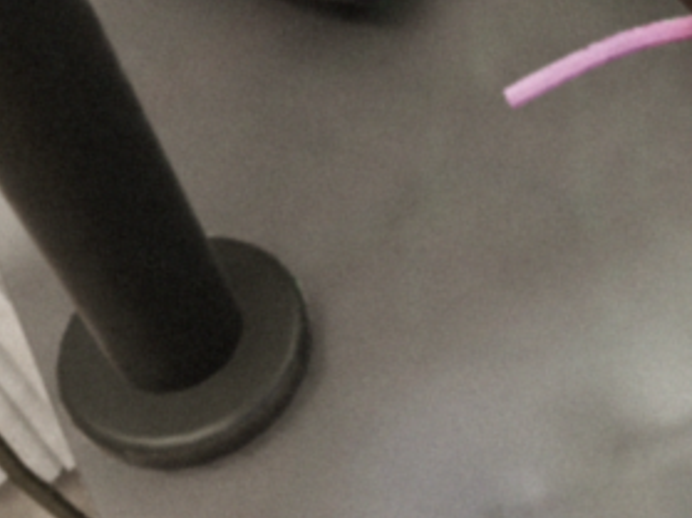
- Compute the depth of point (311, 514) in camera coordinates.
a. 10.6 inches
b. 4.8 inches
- a. 10.6 inches
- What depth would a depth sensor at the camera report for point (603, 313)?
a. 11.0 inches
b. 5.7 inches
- a. 11.0 inches
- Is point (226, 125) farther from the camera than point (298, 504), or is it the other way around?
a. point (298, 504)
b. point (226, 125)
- b. point (226, 125)
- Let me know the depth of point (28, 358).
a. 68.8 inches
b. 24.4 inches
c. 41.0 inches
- c. 41.0 inches
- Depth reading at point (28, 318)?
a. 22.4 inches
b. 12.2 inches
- b. 12.2 inches
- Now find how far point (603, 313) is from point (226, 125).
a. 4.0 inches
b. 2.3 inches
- a. 4.0 inches
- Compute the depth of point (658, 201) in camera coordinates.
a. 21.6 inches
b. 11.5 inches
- b. 11.5 inches
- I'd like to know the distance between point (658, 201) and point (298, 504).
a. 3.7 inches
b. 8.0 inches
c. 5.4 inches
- a. 3.7 inches
